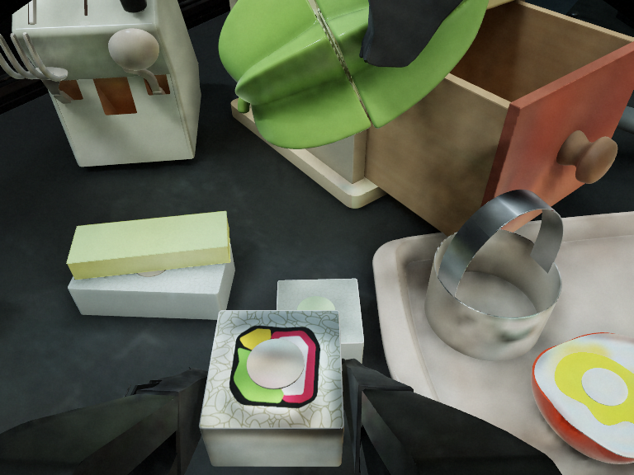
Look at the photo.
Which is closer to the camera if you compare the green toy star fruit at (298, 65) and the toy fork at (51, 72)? green toy star fruit
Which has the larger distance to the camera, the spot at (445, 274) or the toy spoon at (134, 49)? toy spoon at (134, 49)
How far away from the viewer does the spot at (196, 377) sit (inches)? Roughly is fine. 6
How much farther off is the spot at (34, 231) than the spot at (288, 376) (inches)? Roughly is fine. 7
